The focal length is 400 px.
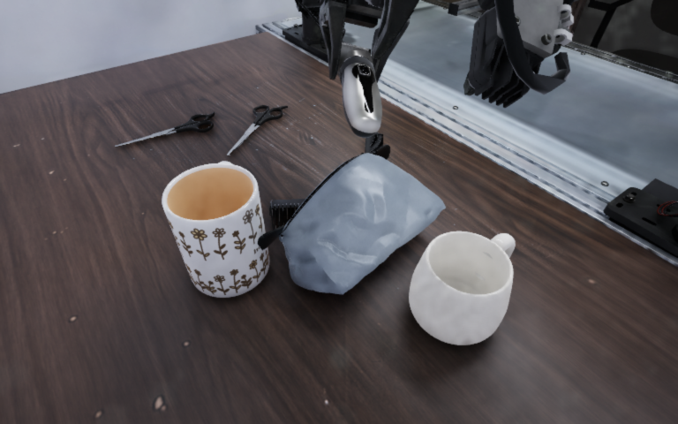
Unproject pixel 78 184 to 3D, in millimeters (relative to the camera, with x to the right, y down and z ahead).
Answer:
(-362, -39, 552)

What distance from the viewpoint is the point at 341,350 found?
375 mm

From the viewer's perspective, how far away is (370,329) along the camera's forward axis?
1.284ft

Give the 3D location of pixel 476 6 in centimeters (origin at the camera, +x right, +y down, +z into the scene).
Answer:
(40.0, -59.8, 115.8)

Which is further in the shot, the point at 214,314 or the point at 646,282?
the point at 646,282

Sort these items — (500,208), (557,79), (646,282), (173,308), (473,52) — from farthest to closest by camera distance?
(500,208)
(646,282)
(173,308)
(473,52)
(557,79)

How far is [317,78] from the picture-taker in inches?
31.82

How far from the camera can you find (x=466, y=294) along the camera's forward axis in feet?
1.08

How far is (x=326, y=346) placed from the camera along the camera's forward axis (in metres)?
0.38

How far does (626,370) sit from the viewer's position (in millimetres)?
364

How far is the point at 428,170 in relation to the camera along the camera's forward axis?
1.916 ft

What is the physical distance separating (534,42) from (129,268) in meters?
0.44

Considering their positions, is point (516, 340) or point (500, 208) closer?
point (516, 340)

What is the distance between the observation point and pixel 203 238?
350 millimetres

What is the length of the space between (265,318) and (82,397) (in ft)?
0.54

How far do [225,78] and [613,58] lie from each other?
34.12 inches

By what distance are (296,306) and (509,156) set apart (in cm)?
41.1
